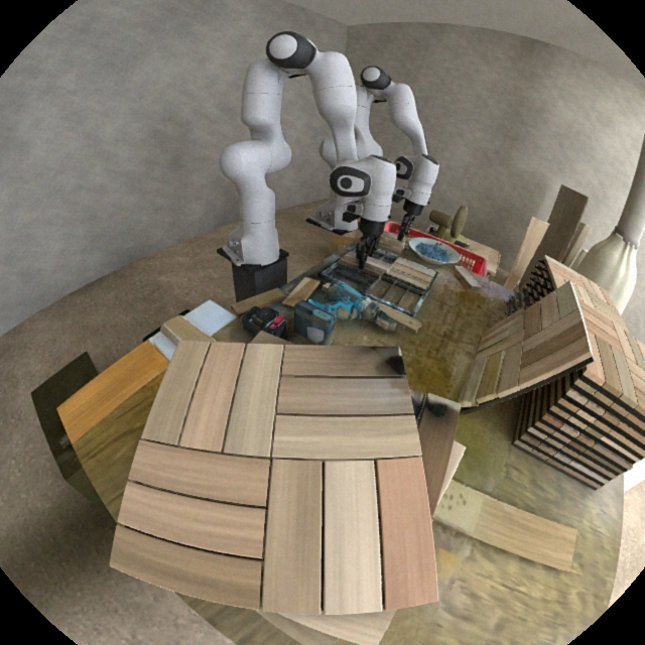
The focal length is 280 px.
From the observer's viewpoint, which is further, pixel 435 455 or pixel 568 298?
pixel 568 298

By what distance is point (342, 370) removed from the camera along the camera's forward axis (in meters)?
0.315

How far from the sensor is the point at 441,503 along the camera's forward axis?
355 mm

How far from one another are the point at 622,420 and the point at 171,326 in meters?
0.966

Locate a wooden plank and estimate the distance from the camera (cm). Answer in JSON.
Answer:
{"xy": [502, 533], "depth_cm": 30.2}

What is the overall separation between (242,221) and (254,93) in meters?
0.389

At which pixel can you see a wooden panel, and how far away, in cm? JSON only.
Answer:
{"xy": [297, 463], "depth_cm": 23.4}

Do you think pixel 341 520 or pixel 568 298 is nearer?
pixel 341 520

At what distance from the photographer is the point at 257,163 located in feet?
2.111

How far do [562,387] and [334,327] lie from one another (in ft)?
1.561

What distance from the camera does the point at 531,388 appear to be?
1.242 ft

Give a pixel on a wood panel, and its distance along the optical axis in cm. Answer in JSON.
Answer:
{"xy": [568, 420], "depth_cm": 34.1}

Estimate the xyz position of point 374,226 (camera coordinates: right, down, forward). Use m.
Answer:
(0.145, -0.270, 0.742)

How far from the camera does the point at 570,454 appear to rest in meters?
0.354

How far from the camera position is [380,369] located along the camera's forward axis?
0.317 m

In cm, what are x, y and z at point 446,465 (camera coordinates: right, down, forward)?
(13.3, 15.3, 25.2)

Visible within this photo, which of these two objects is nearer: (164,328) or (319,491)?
(319,491)

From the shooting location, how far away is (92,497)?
68.6 cm

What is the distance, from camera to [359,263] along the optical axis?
834 millimetres

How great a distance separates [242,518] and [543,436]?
53.6 cm
